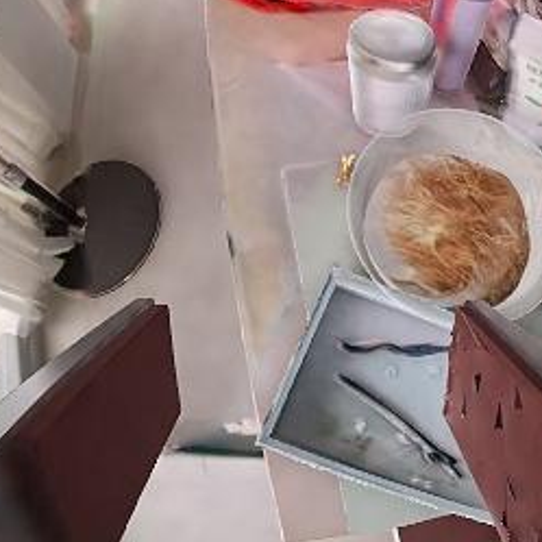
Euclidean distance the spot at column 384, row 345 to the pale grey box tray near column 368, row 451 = 4.7 inches
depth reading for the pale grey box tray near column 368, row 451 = 17.5 inches
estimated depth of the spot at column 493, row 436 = 2.0 inches
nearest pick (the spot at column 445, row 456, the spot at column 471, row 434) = the spot at column 471, row 434
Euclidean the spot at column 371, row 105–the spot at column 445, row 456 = 16.2 inches
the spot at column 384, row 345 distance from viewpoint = 18.5 inches
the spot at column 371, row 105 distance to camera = 19.8 inches
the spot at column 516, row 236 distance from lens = 17.6 inches
